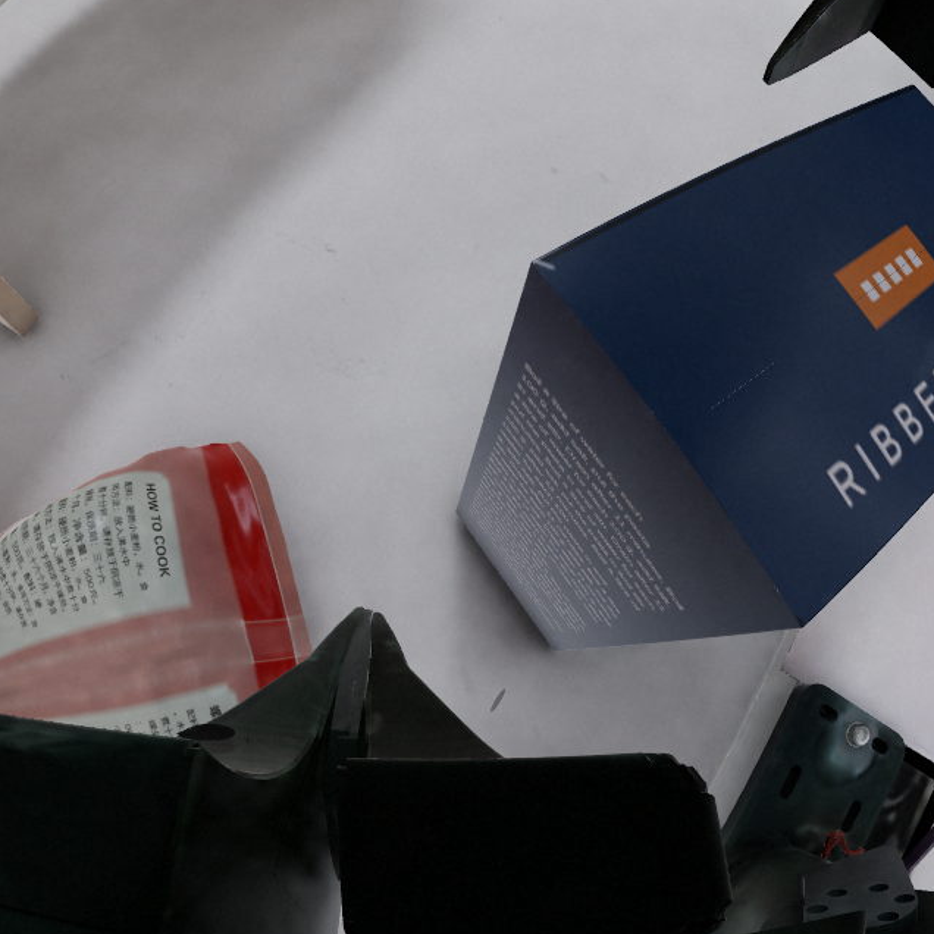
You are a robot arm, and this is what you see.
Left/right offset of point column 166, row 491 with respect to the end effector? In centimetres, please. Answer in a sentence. The arm's lateral step to align the jaws with point column 166, row 491 is 8.1 centimeters to the left.
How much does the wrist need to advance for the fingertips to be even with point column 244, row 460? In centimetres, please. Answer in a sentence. Along where the gripper points, the separation between its tips and point column 244, row 460 is 10.3 centimeters.
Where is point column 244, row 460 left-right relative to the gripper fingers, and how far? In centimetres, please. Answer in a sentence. The arm's lateral step to align the jaws with point column 244, row 460 is 5.9 centimeters to the left.
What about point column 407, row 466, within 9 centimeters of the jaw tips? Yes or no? No
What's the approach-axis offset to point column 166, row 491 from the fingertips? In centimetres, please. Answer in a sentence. The remaining forward travel before the fingers are even with point column 166, row 491 is 7.7 centimeters.
